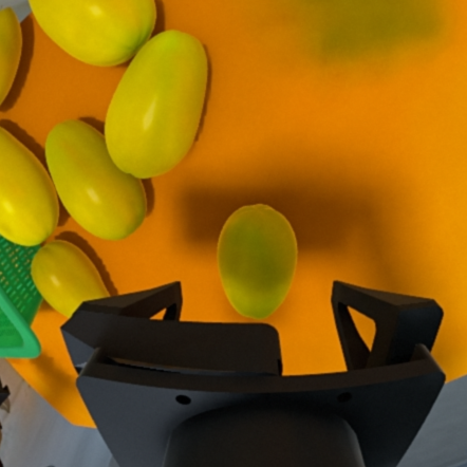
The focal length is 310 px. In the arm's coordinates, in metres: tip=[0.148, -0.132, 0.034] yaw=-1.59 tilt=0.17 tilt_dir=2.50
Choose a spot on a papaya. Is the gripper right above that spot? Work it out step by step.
Papaya: at (264, 232)
Going straight down, the gripper lands at: (262, 253)
Error right in the image ~ 0.001 m
Error up in the image ~ 0.012 m
Image right, in the arm's axes = (cos(yaw), sin(yaw)) = (cos(-1.59), sin(-1.59)) = (-0.019, -1.000)
Image up, in the arm's axes = (-sin(yaw), cos(yaw)) = (1.000, -0.019)
Move = error right * image right + error up * image up = 0.001 * (-0.019, -1.000) + 0.012 * (1.000, -0.019) = (0.012, -0.001) m
New position = tip + move = (0.148, -0.132) + (0.012, -0.001) = (0.160, -0.133) m
Length of the move = sqrt(0.012**2 + (-0.001)**2) = 0.012 m
Lined up (within 0.02 m)? 0.012 < 0.02, so yes
